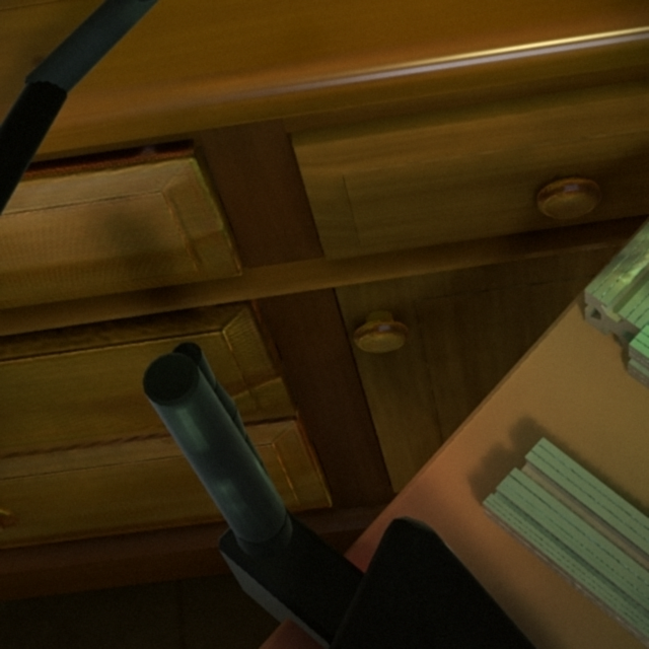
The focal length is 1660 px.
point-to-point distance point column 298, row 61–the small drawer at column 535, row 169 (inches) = 8.6
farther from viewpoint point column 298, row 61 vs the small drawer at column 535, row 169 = small drawer at column 535, row 169
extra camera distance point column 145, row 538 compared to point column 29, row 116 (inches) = 32.3
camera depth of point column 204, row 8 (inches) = 37.4
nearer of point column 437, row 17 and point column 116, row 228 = point column 437, row 17
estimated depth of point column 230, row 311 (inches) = 48.2
